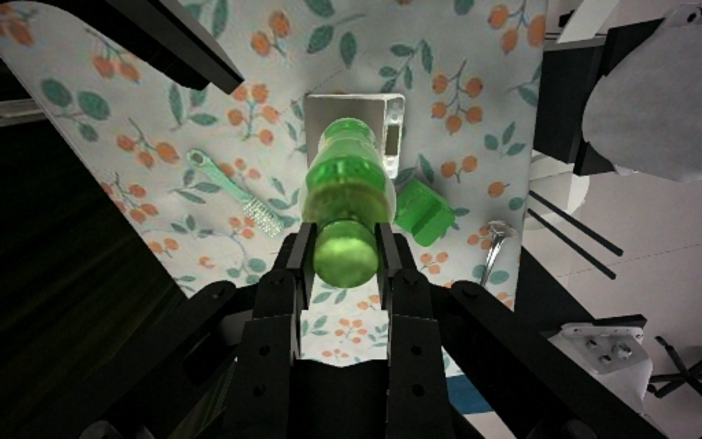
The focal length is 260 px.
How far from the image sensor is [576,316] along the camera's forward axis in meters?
0.55

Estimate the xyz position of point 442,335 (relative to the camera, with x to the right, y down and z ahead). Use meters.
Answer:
(0.031, 0.039, 0.089)

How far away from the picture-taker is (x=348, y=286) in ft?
0.41

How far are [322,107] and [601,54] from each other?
0.33m

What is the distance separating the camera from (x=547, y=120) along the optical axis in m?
0.39

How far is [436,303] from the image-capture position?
0.286ft

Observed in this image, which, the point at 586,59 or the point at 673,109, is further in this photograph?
the point at 586,59

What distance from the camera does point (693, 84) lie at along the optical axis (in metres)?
0.24

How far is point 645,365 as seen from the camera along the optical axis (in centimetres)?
47.3

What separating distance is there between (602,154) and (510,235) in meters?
0.15

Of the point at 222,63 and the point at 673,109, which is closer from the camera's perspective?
the point at 222,63

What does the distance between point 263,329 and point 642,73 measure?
427 mm

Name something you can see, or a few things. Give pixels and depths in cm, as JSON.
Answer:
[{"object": "silver spoon", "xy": [505, 228], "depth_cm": 39.7}, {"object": "green toy block", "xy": [425, 222], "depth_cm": 34.7}, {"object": "light green brush", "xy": [269, 216], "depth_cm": 39.6}, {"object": "green bottle", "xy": [358, 179], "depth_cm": 14.1}]

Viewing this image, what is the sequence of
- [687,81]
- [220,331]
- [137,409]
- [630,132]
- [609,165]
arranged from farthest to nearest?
[609,165] > [630,132] > [687,81] > [220,331] > [137,409]

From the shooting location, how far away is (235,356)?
0.295 feet

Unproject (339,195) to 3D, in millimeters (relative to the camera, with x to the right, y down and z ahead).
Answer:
(-6, -12, 134)

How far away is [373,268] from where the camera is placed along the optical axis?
11.9 cm

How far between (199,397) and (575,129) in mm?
465
